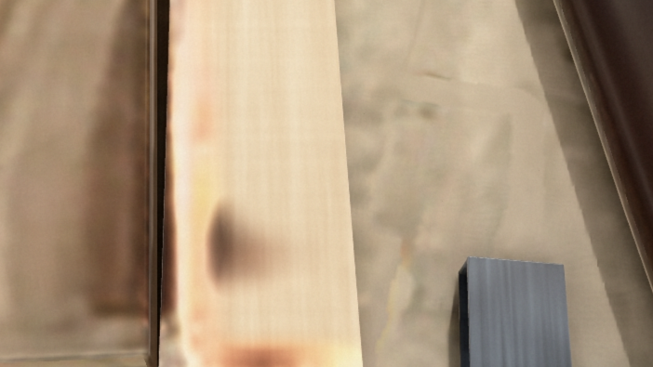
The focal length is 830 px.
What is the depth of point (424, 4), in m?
0.265
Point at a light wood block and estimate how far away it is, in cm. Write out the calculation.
Position in the image: (258, 282)
Opposite edges: (164, 171), (347, 171)
Apparent size = 347 − 164 = 183 px
True size ≈ 4.7 cm
Depth = focal length × true size ÷ apparent size = 830 × 4.7 ÷ 183 = 21.3 cm
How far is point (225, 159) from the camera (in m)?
0.214
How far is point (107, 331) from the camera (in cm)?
19.4
